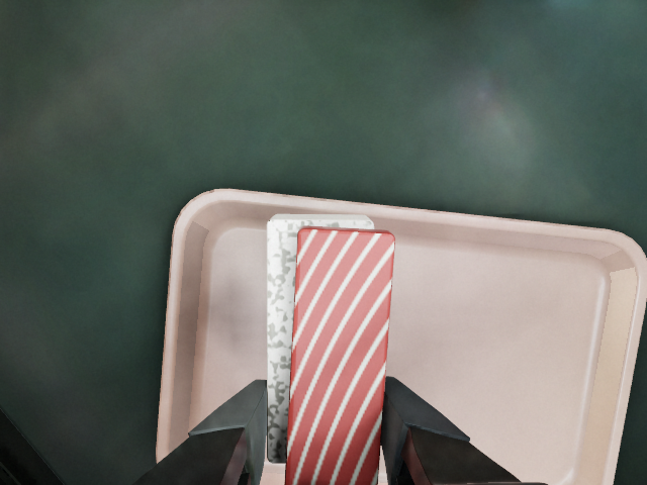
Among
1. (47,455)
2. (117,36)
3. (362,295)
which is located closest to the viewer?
(362,295)

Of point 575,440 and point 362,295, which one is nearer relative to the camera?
point 362,295

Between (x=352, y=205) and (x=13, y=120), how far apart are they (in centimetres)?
15.9

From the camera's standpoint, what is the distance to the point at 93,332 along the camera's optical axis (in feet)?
0.914

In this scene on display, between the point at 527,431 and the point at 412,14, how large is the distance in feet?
0.685

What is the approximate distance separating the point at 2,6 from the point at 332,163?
16.3 cm

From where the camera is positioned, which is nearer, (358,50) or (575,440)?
(358,50)

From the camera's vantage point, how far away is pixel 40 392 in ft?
0.924

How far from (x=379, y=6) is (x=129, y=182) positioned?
140 millimetres

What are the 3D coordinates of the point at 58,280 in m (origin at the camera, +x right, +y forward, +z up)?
(-0.126, 0.275, -0.018)

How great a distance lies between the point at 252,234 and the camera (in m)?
0.272

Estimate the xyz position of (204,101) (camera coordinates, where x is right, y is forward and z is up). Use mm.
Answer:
(-54, 266, 65)

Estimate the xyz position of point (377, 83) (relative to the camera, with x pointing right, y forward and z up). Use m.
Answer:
(0.025, 0.267, 0.073)

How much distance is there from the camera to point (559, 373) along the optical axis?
0.936 ft

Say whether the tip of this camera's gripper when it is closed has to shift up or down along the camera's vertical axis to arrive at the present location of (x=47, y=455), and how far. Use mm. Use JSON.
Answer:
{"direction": "down", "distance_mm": 60}

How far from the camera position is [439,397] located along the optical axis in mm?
285

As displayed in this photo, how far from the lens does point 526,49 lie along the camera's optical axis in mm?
266

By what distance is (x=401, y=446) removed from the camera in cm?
14.8

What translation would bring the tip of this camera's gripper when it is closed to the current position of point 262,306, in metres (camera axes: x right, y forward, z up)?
(-0.029, 0.095, 0.015)

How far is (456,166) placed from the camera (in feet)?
0.894

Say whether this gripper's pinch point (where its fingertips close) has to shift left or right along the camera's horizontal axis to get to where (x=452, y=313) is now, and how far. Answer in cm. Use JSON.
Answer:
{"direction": "right", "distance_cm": 6.2}

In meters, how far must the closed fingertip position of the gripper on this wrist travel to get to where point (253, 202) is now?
0.105

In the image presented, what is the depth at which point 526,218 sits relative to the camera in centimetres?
27.7

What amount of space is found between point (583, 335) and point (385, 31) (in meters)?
0.174

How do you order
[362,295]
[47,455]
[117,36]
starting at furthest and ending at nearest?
[47,455]
[117,36]
[362,295]

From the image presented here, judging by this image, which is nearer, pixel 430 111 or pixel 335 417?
pixel 335 417

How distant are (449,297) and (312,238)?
0.472 feet
